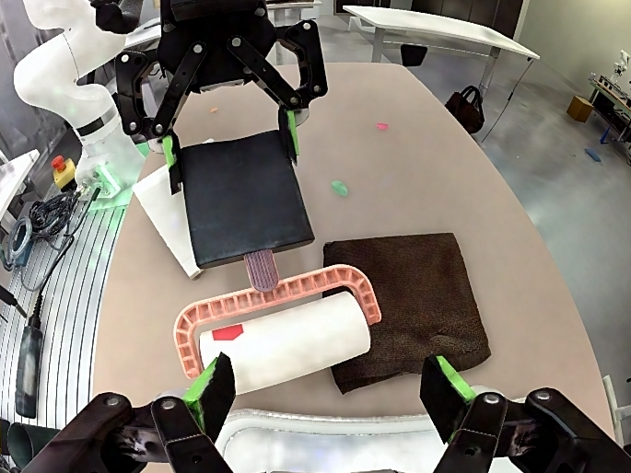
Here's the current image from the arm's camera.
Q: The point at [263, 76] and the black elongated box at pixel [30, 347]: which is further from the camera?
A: The black elongated box at pixel [30, 347].
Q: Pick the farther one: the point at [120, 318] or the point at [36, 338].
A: The point at [36, 338].
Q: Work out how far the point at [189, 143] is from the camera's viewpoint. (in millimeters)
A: 437 millimetres.
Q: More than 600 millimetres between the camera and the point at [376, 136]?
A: No.
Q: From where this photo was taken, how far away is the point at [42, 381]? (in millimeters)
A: 304 millimetres.
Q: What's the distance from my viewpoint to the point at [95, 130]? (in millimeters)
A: 430 millimetres.
